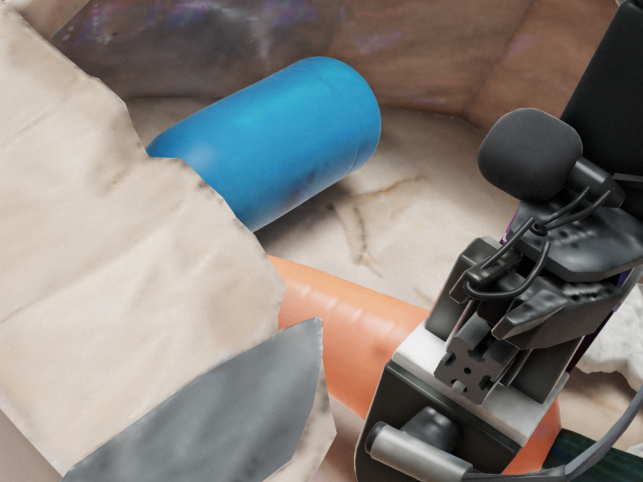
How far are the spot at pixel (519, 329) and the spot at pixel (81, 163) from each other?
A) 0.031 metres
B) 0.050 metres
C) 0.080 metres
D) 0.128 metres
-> C
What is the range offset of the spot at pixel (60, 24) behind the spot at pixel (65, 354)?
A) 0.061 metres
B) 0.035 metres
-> A
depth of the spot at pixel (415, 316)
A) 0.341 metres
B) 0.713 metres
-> A
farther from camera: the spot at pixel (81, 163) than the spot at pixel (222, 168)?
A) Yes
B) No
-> B
